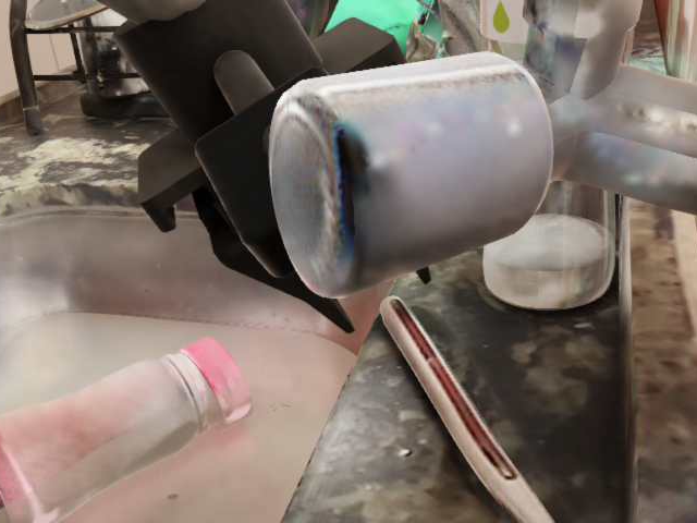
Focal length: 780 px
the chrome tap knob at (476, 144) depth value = 5.2in
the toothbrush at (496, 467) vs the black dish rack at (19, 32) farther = the black dish rack
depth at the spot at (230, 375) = 19.0in
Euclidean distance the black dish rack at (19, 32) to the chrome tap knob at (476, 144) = 23.8in
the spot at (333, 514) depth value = 10.2in
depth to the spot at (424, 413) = 11.9in
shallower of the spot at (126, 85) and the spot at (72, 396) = the spot at (72, 396)
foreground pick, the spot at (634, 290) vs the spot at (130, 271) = the spot at (634, 290)
